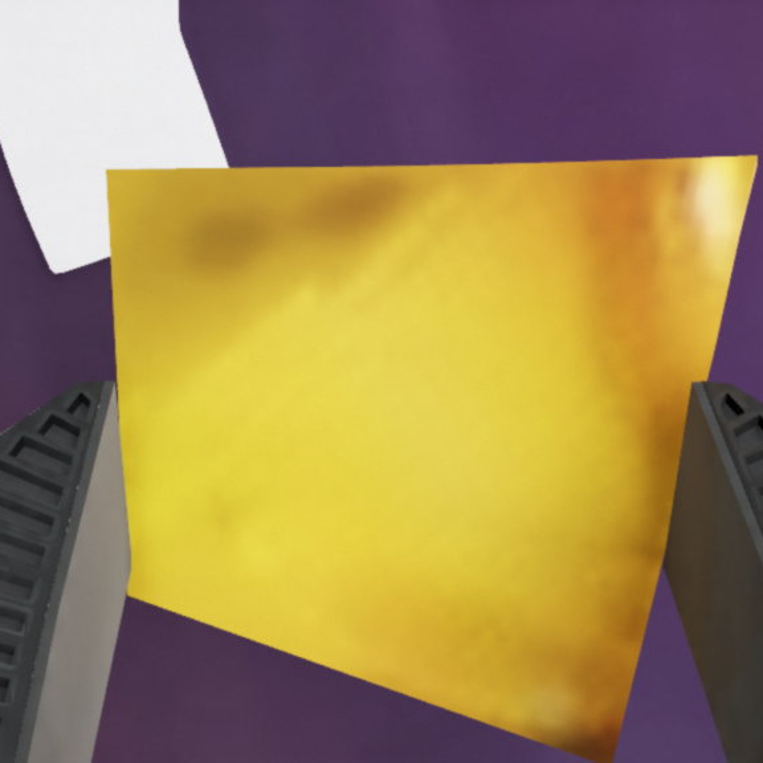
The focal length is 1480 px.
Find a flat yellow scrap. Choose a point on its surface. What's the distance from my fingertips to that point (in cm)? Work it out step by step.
Where the fingertips would meet: at (398, 445), depth ≈ 18.0 cm
Flat yellow scrap: at (440, 345), depth ≈ 17.8 cm
Forward = object depth - fingertip depth = 17.8 - 18.0 = -0.2 cm
Right of the fingertips ≈ 0.5 cm
Down from the fingertips ≈ -1.2 cm
Distance = √(forward² + right² + down²) = √((-0.2)² + 0.5² + (-1.2)²) = 1.3 cm
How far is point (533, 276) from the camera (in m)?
0.177
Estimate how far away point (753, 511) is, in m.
0.148
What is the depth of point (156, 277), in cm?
17.6
